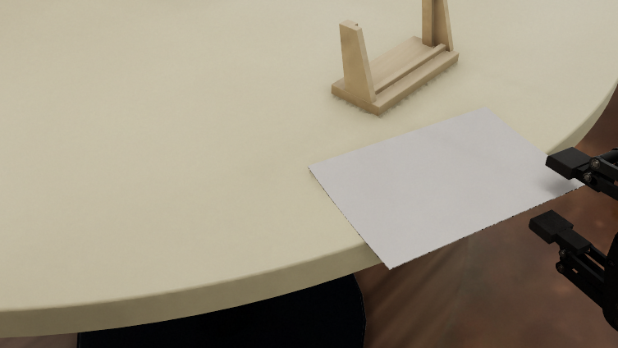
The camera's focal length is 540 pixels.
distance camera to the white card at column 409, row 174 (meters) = 0.326
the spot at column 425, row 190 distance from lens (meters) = 0.315
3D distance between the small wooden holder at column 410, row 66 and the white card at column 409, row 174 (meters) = 0.108
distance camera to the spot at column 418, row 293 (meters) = 1.179
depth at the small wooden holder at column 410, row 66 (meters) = 0.397
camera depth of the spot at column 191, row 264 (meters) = 0.274
